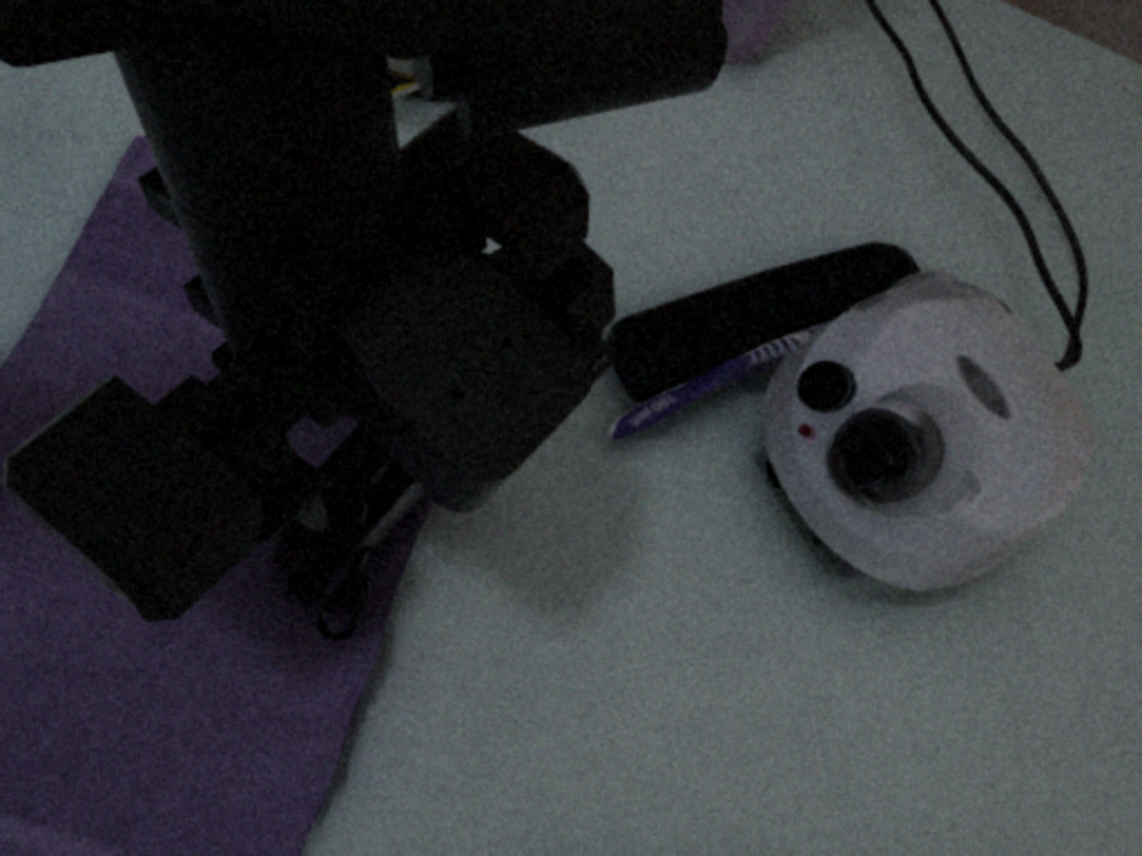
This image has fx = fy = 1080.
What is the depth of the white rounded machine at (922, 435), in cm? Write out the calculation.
Real size ≈ 13.9 cm
Edge pixels: (794, 525), (1044, 352)
Apparent size = √((1044 - 794)² + (525 - 352)²) = 304 px
Distance = focal length · real size / apparent size = 1080 · 13.9 / 304 = 49.4 cm
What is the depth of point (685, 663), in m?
0.47
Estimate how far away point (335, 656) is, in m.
0.42
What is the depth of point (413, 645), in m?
0.44
